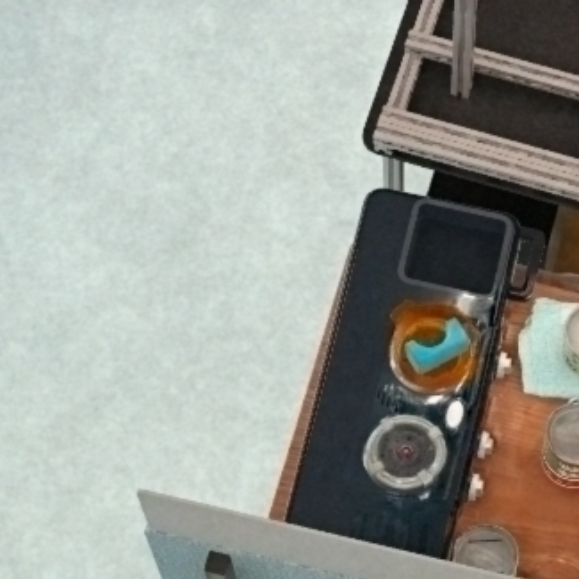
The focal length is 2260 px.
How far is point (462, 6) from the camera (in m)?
2.392
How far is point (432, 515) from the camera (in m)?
2.362
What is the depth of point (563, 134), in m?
2.557
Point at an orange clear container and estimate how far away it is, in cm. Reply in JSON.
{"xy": [408, 319], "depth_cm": 240.1}
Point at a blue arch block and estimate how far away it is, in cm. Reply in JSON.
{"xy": [451, 344], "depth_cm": 238.3}
